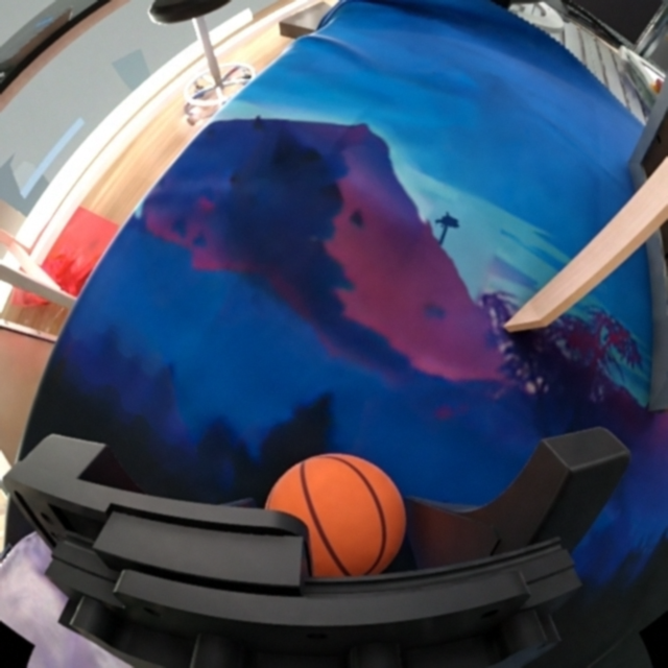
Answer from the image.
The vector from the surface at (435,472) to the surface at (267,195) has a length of 19.1 cm.
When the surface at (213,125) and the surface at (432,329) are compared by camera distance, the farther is the surface at (213,125).
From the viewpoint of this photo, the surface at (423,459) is 16.1 cm away.
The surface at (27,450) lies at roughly 15.3 cm from the camera.
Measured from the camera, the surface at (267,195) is 18.9 cm away.
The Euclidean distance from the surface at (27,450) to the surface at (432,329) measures 29.5 cm.
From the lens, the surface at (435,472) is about 15.9 cm away.
